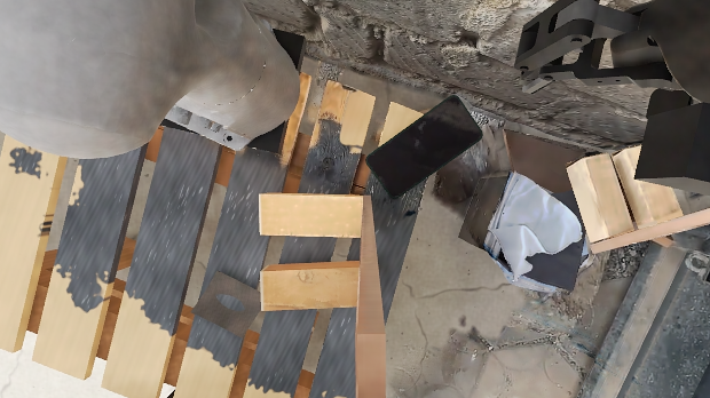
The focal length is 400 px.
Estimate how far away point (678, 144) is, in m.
0.139
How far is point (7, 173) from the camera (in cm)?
63.1
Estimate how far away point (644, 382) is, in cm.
89.5
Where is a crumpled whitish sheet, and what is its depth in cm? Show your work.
Position in the image: (549, 222)
Edge pixels: (506, 188), (547, 253)
Apparent size = sqrt((547 - 506)^2 + (253 - 188)^2) = 77 px
True size ≈ 15.0 cm
Depth = focal length * true size / apparent size = 400 * 15.0 / 77 = 77.9 cm
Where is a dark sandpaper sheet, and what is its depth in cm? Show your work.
Position in the image: (238, 320)
Edge pixels: (205, 291), (255, 316)
Apparent size = sqrt((255 - 205)^2 + (316 - 291)^2) = 56 px
True size ≈ 8.8 cm
Depth = focal length * true size / apparent size = 400 * 8.8 / 56 = 62.9 cm
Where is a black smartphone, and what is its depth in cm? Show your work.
Position in the image: (396, 178)
Edge pixels: (378, 180), (470, 114)
Apparent size = sqrt((470 - 378)^2 + (180 - 114)^2) = 113 px
True size ≈ 16.9 cm
Depth = focal length * true size / apparent size = 400 * 16.9 / 113 = 59.8 cm
